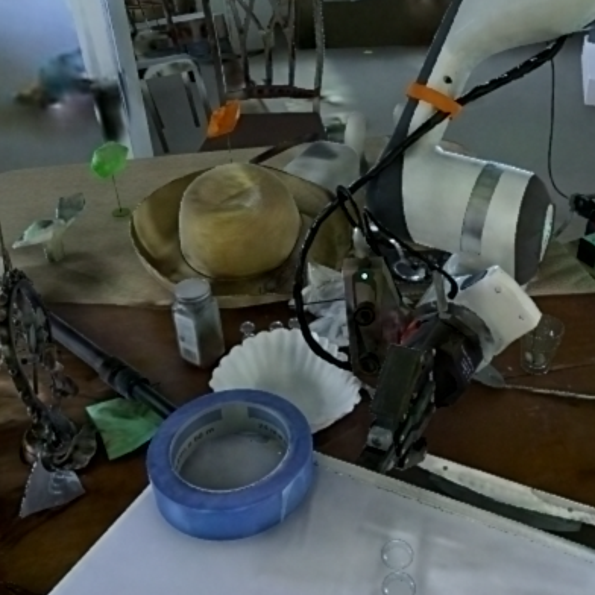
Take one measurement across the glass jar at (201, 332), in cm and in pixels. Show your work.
Real span ≈ 5.5 cm
Edge pixels: (176, 337), (221, 330)
Apparent span = √((221 − 176)² + (337 − 330)²) = 46 px
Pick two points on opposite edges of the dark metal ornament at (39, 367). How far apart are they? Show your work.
Real span ≈ 21.0 cm
Edge pixels: (22, 270), (56, 461)
Apparent span = √((56 − 22)² + (461 − 270)²) = 194 px
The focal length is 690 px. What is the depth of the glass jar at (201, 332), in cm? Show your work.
Distance from the camera = focal length × real span ÷ apparent span = 690 × 5.5 ÷ 46 = 82.5 cm
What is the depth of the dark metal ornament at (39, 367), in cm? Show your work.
Distance from the camera = focal length × real span ÷ apparent span = 690 × 21.0 ÷ 194 = 74.7 cm
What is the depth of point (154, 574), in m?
0.398
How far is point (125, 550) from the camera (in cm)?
41.2
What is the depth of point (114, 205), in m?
1.231
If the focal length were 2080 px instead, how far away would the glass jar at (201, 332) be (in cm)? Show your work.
Distance from the camera = focal length × real span ÷ apparent span = 2080 × 5.5 ÷ 46 = 248.7 cm
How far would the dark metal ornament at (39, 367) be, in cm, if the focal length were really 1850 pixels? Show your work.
Distance from the camera = focal length × real span ÷ apparent span = 1850 × 21.0 ÷ 194 = 200.3 cm
